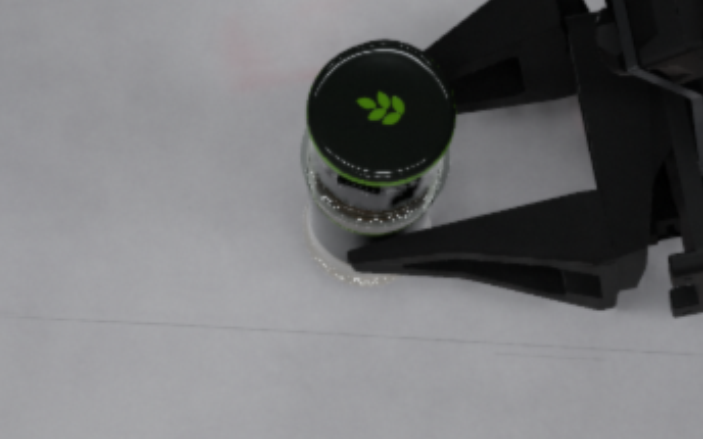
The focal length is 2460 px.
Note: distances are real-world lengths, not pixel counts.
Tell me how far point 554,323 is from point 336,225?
10.3cm

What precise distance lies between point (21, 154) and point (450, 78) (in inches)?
6.27

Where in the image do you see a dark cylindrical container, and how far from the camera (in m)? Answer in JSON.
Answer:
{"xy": [375, 90], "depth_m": 0.654}

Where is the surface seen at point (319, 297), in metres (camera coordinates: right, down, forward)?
(-0.010, 0.024, 0.776)

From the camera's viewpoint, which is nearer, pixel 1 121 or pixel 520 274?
pixel 520 274

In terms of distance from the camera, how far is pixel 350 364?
77.1 centimetres

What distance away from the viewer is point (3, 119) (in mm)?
793

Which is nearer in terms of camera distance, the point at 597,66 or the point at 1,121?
the point at 597,66

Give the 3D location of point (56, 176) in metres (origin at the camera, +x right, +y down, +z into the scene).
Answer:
(-0.095, -0.014, 0.787)

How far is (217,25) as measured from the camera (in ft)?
2.628

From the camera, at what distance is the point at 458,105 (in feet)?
2.403

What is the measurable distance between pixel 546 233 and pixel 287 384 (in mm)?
128

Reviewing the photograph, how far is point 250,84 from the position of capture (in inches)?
31.32

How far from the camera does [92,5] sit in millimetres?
803

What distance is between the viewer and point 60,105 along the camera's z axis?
794 millimetres

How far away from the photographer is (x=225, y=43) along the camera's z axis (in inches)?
31.46

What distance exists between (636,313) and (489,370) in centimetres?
5.0
